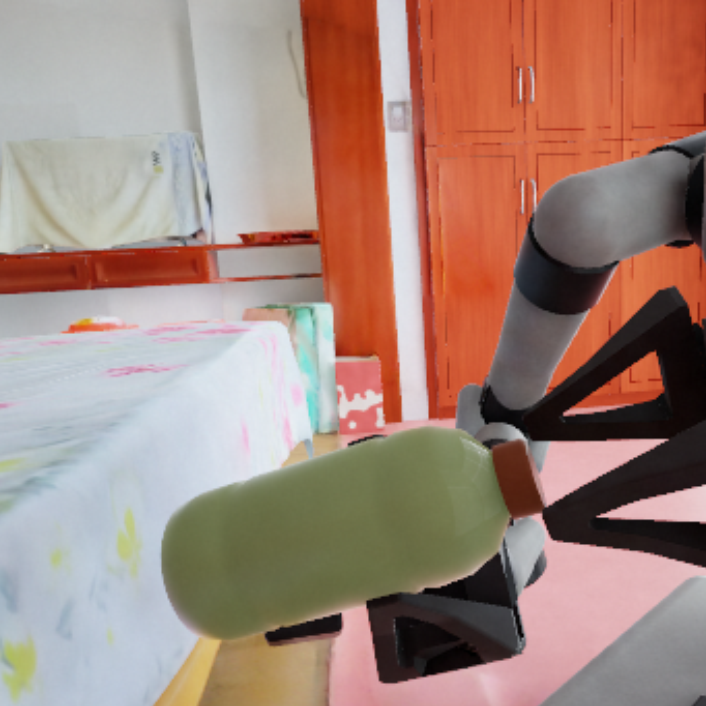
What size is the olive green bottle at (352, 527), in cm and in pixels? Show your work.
Physical size ≈ 13.5 cm
Opposite edges: (163, 582), (498, 485)
Size in pixels = sqrt((498 - 163)^2 + (582 - 485)^2) = 349 px
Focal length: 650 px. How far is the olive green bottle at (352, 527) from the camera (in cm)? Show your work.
Distance from the camera = focal length * physical size / size in pixels = 650 * 13.5 / 349 = 25.1 cm
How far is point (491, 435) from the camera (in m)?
0.669
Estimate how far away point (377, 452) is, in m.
0.250
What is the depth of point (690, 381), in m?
0.265
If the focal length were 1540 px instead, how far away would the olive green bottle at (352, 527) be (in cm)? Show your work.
Distance from the camera = focal length * physical size / size in pixels = 1540 * 13.5 / 349 = 59.6 cm
